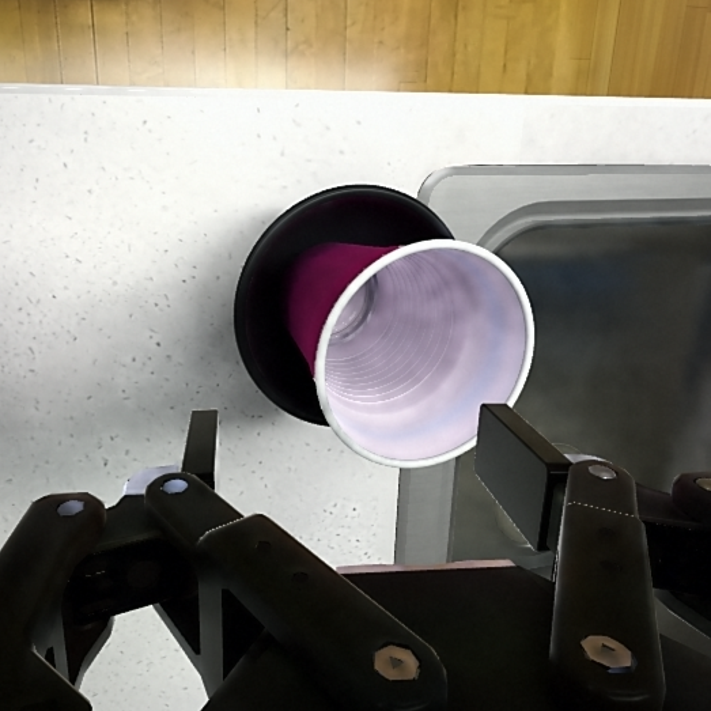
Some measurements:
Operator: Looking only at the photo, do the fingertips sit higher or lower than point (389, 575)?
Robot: The fingertips are higher in the photo.
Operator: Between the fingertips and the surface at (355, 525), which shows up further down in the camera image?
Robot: In the camera image, the surface at (355, 525) appears further down.
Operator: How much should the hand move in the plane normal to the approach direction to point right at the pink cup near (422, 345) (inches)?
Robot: You'd move 2.5 inches right and 0.6 inches down.
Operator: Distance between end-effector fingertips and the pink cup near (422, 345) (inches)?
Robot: 5.5 inches, roughly.
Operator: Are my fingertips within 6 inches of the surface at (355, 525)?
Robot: No
